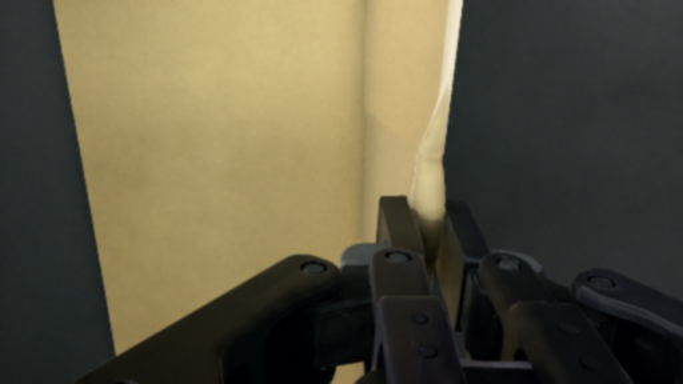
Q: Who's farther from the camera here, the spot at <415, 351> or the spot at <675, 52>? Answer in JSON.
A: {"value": "spot at <675, 52>"}
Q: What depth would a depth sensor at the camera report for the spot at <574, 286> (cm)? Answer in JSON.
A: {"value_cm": 12.3}
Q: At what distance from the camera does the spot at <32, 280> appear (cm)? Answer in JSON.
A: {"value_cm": 34.4}
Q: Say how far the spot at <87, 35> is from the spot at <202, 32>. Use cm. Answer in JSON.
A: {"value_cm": 5.5}
